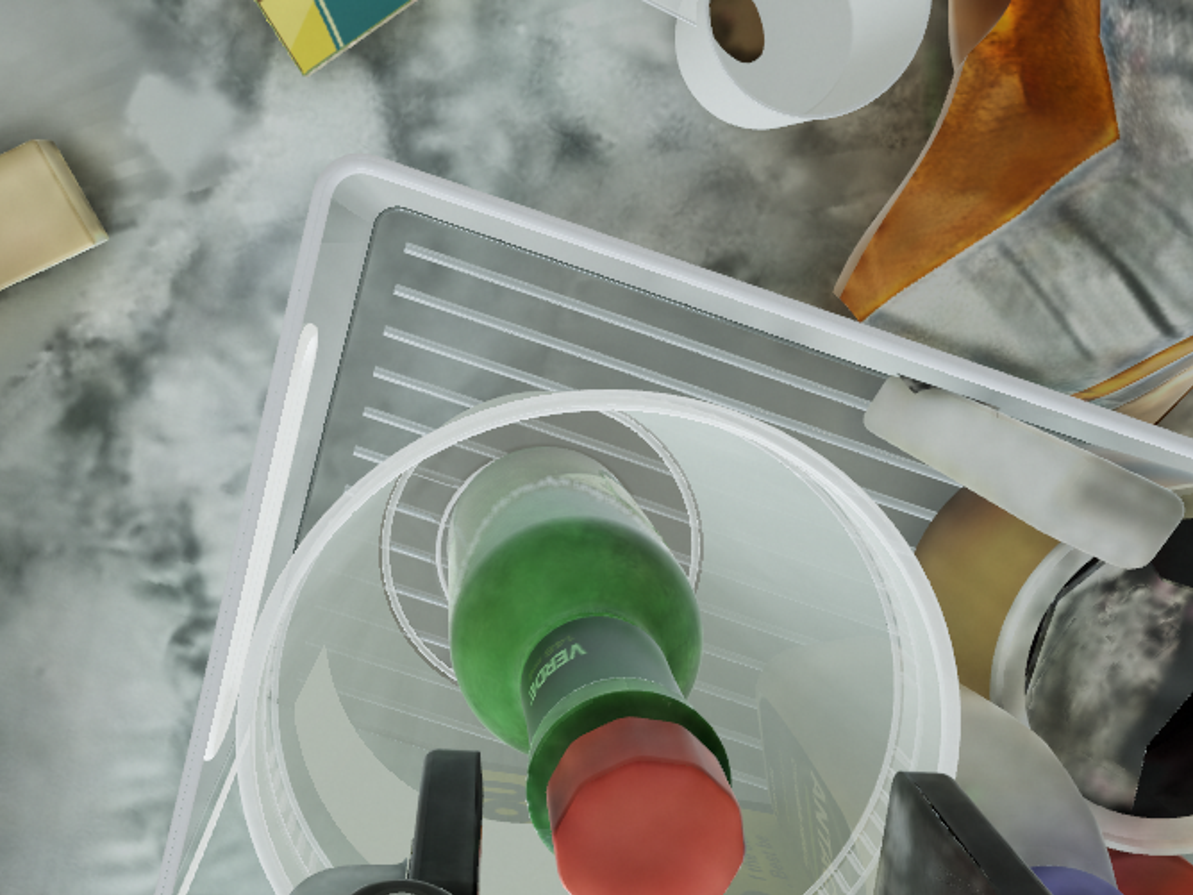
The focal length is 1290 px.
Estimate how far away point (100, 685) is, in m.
0.347
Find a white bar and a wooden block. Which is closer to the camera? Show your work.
White bar: at (984, 438), depth: about 26.9 cm
Wooden block: at (20, 199), depth: about 30.0 cm
Comparison: 26.9 < 30.0
Closer: white bar
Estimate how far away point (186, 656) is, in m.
0.345
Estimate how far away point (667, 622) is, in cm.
22.8
